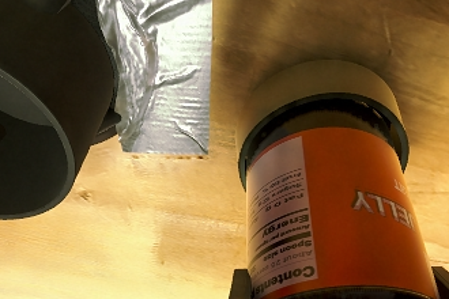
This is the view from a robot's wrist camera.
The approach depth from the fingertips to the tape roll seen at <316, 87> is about 0.021 meters.
